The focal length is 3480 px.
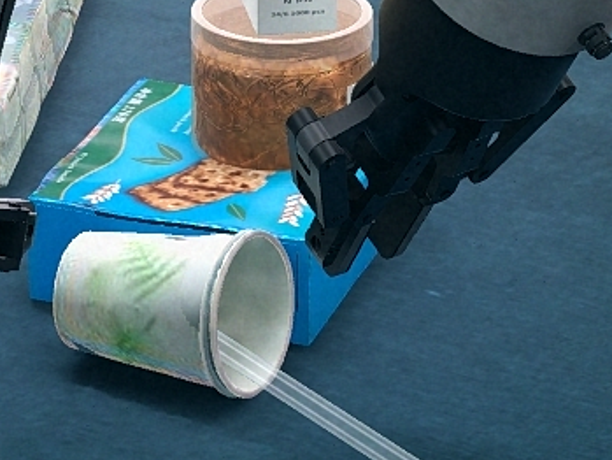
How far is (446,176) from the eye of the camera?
4.567 feet

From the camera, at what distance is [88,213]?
5.051 ft

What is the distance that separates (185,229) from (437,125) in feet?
0.715

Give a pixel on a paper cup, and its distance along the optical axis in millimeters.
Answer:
(99,280), 1484 millimeters

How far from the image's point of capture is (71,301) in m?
1.490

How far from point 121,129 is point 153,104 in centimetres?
3.2

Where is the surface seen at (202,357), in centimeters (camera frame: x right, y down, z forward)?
(-4.3, 5.3, 145.8)

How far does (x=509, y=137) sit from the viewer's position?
1.398 metres

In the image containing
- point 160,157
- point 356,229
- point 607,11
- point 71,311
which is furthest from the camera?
point 160,157

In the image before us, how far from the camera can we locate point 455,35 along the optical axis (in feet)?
4.220

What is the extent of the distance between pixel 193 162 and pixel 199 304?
150mm

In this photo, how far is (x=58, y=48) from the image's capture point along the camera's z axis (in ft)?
5.988

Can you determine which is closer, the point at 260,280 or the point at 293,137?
the point at 293,137

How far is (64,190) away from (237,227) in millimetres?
88

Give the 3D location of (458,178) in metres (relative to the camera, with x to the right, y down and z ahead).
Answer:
(0.061, -0.021, 1.400)

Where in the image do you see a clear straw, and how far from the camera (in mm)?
(363, 441), 1426 mm

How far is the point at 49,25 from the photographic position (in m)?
1.817

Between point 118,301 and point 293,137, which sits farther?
point 118,301

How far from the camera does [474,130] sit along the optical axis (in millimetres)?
1359
